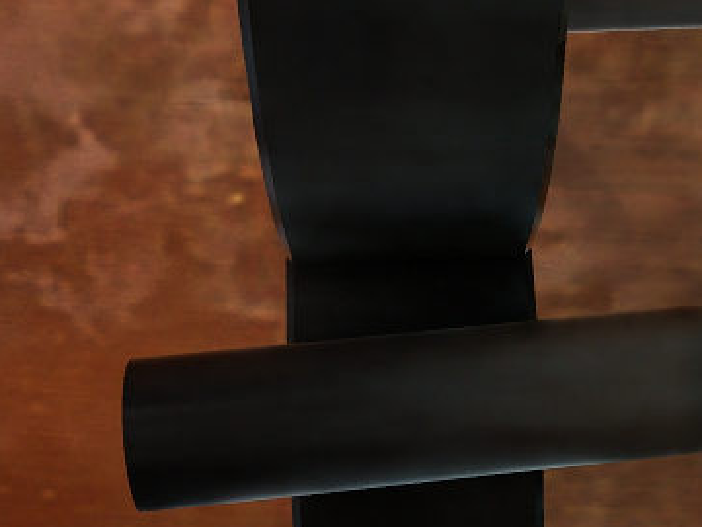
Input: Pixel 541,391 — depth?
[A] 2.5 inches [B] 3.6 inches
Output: [A] 2.5 inches
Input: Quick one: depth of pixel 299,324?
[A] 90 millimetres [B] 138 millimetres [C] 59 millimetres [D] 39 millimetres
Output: [A] 90 millimetres
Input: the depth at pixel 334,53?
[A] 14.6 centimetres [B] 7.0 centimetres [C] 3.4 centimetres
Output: [B] 7.0 centimetres
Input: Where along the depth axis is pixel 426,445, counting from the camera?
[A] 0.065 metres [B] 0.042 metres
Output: [A] 0.065 metres
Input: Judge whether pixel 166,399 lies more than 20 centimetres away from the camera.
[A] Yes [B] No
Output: [B] No
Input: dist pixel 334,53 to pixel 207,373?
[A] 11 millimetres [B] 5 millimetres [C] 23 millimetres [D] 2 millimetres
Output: [C] 23 millimetres
